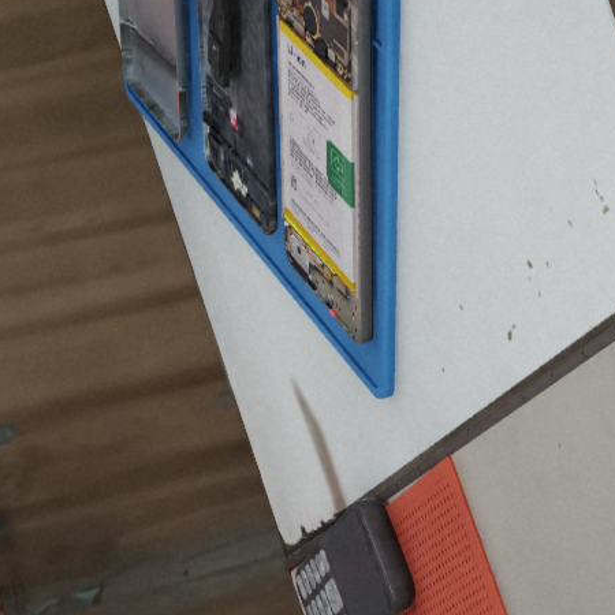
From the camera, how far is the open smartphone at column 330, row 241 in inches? 39.3 inches
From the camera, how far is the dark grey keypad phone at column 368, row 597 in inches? 41.0 inches
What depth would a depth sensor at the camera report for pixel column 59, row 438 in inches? 83.0 inches
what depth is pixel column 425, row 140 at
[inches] 36.2 inches
